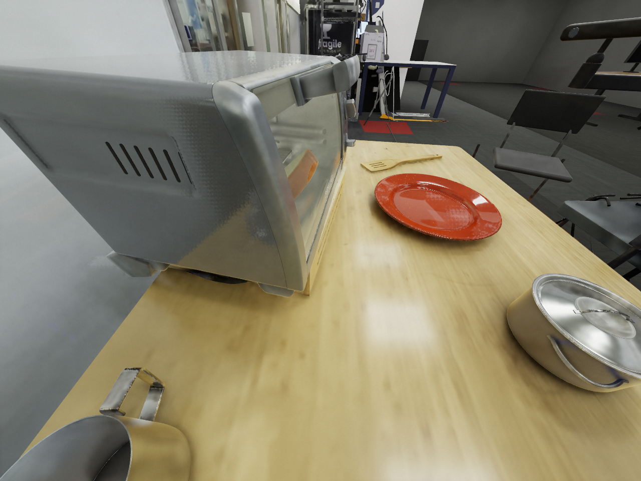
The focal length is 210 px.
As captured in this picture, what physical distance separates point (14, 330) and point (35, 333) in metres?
0.03

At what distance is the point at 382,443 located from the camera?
0.623ft

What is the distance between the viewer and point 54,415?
0.636ft

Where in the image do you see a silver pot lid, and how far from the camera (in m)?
[561,297], 0.243 m

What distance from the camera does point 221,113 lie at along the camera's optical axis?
0.11 meters

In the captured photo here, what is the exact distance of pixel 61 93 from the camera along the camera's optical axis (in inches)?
4.93

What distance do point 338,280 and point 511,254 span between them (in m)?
0.33

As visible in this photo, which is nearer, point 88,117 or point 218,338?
point 88,117

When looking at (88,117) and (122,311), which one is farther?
(122,311)

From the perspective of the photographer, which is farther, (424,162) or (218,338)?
(424,162)

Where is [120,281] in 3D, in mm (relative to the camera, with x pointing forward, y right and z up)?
(464, -441, -91)

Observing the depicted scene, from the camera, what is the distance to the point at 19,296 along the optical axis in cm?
31.0

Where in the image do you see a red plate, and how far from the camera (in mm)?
(464, 221), 438 mm

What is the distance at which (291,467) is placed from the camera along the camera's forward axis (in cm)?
17.7

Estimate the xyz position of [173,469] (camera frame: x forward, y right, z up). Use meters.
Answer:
(0.150, -0.105, -0.163)

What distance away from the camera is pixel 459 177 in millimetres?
604

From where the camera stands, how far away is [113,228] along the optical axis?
0.692 feet

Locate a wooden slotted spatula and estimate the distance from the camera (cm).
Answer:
(379, 165), 63.3 cm

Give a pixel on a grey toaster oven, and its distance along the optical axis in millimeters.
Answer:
(208,117), 117 millimeters

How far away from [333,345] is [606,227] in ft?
2.02

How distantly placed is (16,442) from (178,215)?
0.48 meters
